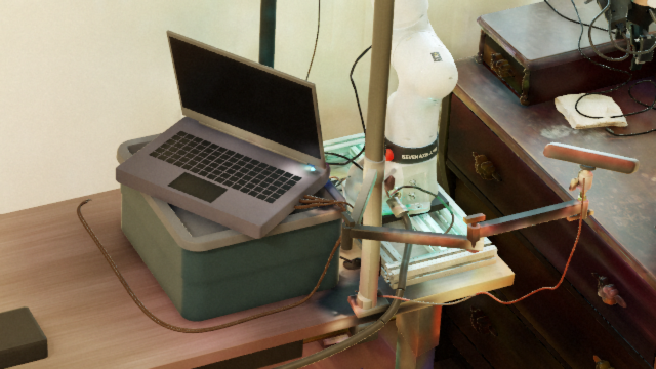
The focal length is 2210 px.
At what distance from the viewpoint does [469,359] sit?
548.7 cm

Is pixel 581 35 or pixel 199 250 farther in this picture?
pixel 581 35

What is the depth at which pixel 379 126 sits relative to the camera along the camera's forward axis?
418.4cm

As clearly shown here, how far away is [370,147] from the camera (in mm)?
4217

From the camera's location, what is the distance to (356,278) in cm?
452.4

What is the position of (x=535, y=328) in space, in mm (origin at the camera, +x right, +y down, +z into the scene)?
(484, 335, 5138)

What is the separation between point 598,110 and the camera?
197.82 inches

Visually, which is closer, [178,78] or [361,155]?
[178,78]

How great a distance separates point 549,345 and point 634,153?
19.95 inches

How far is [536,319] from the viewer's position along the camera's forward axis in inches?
201.52

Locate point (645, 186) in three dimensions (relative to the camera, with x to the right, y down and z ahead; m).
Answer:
(0.692, 0.003, 4.811)

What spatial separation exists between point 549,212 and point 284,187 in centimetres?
59.3

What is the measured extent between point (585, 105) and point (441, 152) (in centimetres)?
42.1

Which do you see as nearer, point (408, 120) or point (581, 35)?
point (408, 120)

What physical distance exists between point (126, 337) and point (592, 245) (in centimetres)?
106.4

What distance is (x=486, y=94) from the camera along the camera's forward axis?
5.10 m

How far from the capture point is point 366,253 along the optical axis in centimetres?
435.9

